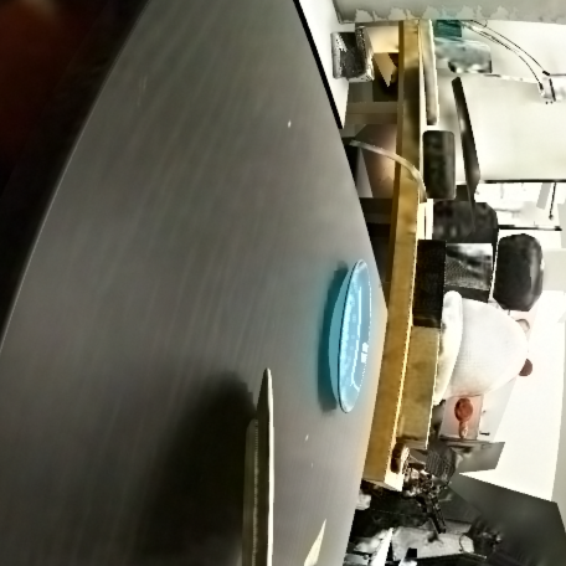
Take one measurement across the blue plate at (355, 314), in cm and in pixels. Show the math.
Real size ≈ 8.8 cm
Opposite edges: (341, 408), (357, 260)
Size in pixels = sqrt((357 - 341)^2 + (408 - 260)^2) = 149 px
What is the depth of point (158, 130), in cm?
10.5
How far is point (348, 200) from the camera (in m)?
0.30
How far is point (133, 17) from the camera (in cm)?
9.3
